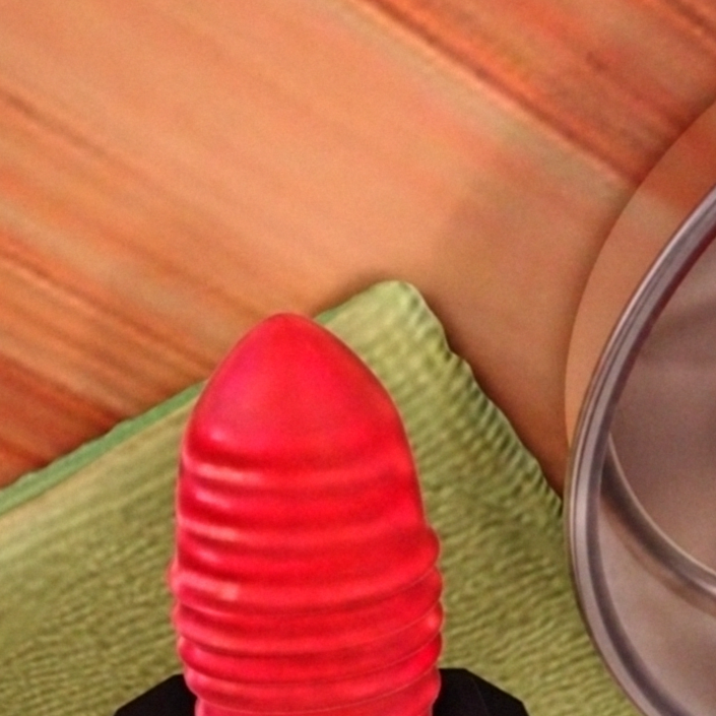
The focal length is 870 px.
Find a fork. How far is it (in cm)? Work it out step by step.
Pixel: (294, 531)
Edge pixels: (167, 583), (442, 583)
Size in pixels = 442 - 167 = 275 px
Actual size ≈ 2.4 cm
Distance = focal length · actual size / size in pixels = 870 · 2.4 / 275 = 7.6 cm
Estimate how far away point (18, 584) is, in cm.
11.5
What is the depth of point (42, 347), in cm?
10.8
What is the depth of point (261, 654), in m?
0.07
